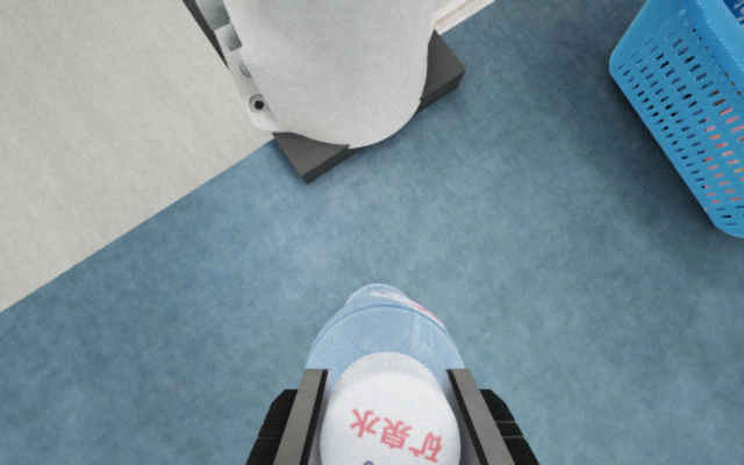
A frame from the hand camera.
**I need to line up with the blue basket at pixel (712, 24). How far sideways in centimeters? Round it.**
Right 20 centimeters

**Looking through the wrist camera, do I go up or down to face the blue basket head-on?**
Up

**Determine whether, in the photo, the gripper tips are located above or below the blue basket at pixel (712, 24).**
Below

